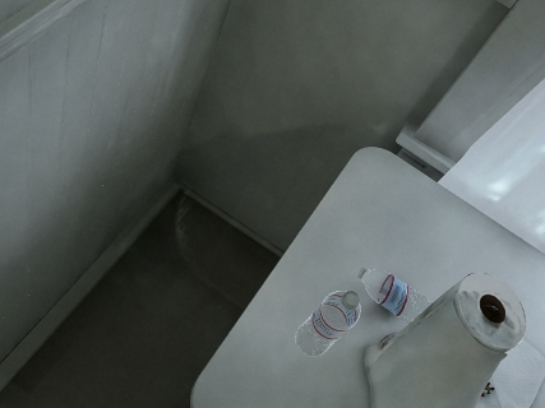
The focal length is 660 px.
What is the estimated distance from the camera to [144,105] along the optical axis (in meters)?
1.486

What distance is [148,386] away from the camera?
5.952 feet

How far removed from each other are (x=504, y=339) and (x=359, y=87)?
30.26 inches

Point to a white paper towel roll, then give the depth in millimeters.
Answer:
(423,404), 1067 millimeters

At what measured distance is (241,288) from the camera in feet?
6.783

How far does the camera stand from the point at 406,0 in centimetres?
136.5

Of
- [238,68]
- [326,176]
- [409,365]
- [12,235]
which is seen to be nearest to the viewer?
[409,365]

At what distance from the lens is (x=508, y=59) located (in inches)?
51.30

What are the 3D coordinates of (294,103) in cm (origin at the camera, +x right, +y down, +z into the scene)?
(5.6, -26.1, 170.8)

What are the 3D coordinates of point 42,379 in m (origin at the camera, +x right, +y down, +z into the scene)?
(-0.616, 0.470, 1.736)

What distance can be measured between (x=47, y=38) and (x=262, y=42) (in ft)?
2.530

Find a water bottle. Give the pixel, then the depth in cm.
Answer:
(319, 335), 111.5 cm

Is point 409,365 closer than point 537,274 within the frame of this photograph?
Yes

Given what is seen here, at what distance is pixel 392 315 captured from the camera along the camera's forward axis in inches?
50.98

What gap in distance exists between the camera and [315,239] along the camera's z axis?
133.6 cm

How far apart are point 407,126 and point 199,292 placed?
0.845 metres

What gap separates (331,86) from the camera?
1610 mm

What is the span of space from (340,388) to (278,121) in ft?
2.698

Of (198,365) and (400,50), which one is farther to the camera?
(198,365)
